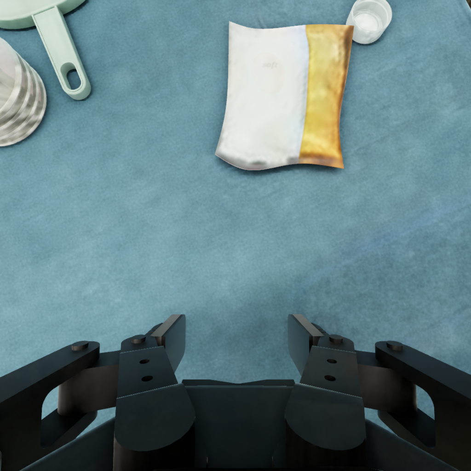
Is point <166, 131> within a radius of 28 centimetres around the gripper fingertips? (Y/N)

Y

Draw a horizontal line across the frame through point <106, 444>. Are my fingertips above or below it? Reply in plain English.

The fingertips appear above point <106, 444> in the frame.

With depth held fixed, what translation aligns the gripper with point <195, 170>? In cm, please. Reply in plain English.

Roughly 3.4 centimetres to the left and 11.2 centimetres up.

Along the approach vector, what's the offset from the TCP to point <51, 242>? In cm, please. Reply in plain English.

Close to 5.9 centimetres.

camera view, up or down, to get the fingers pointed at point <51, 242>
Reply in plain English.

Up from the camera's view.

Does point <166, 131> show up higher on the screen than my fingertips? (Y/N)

Y.

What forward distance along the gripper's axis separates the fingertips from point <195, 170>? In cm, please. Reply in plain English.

5.9 centimetres along the approach axis.

